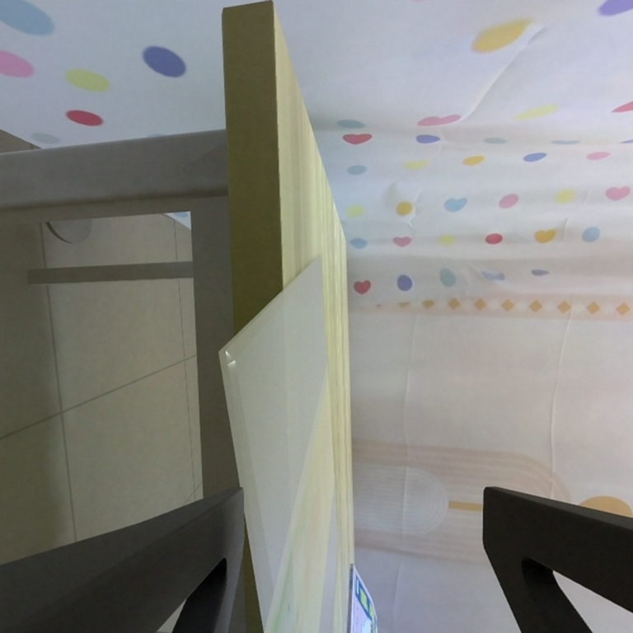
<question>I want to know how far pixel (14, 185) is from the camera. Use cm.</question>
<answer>20.8 cm</answer>
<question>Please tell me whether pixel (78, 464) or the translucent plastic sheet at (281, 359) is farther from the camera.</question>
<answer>pixel (78, 464)</answer>
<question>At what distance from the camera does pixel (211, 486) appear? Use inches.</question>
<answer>8.1 in</answer>
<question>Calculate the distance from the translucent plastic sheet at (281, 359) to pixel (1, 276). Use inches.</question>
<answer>35.4 in</answer>
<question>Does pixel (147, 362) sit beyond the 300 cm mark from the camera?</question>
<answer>no</answer>
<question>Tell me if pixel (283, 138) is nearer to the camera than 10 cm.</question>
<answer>no</answer>
